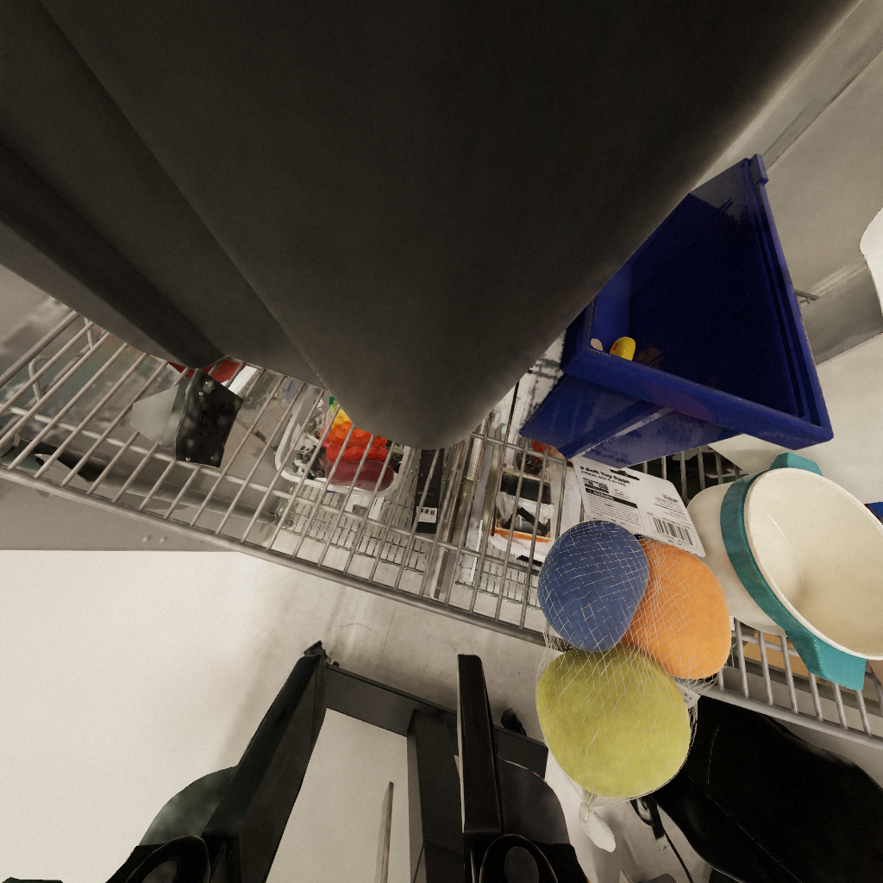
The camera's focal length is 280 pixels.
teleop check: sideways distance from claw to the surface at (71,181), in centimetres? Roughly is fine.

14 cm to the left

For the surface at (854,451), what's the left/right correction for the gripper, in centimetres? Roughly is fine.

33 cm to the right

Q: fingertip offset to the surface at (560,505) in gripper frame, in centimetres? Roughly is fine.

12 cm to the right, 0 cm up and 16 cm forward

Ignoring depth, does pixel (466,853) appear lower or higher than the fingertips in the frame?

lower

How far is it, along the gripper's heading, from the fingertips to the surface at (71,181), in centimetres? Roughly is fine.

approx. 5 cm

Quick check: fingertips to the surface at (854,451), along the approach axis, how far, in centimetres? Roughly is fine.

approx. 13 cm

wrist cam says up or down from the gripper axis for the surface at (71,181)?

up

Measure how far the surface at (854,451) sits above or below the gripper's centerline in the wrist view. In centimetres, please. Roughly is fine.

5 cm up

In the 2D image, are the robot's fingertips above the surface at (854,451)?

no

